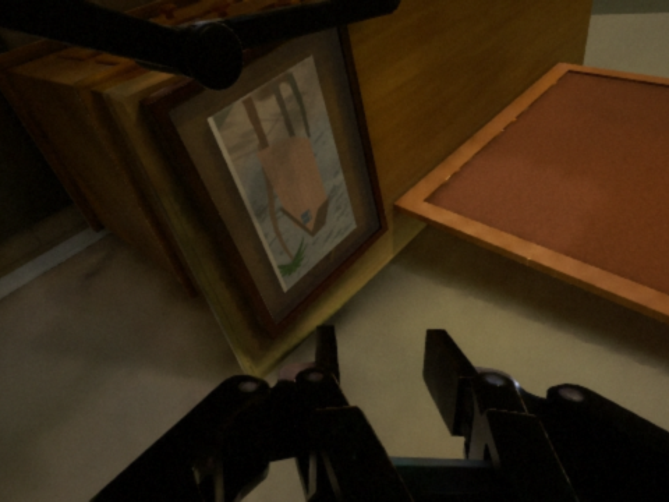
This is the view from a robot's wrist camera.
fingertip plane to pixel 379,14: 22.0 cm.
pixel 379,14 in-plane fingertip correction: 2.7 cm right, 18.3 cm up.
pixel 226,29 depth estimate: 20.1 cm.
pixel 262,35 height off gripper centerline, wrist view: 14.8 cm up.
fingertip approach offset of pixel 262,35: 14.0 cm.
required lateral move for pixel 262,35: Left.
